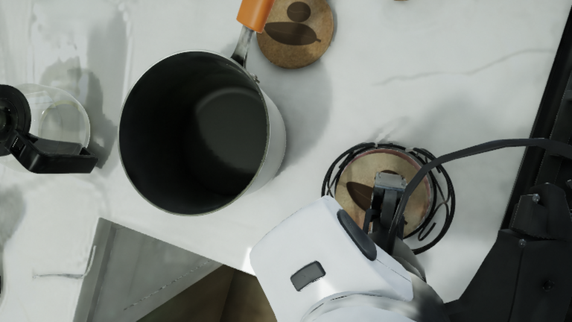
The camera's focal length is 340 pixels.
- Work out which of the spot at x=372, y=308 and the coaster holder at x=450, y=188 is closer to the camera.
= spot at x=372, y=308
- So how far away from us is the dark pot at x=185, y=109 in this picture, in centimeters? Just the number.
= 44.9
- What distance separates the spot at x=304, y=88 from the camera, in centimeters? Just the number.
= 42.7
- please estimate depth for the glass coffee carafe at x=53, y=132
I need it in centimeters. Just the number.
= 43.9
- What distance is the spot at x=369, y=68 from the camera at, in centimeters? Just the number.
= 40.7
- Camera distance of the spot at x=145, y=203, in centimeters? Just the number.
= 48.2
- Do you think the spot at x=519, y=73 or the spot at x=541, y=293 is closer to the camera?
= spot at x=541, y=293
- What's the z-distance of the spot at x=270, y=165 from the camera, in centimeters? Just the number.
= 37.4
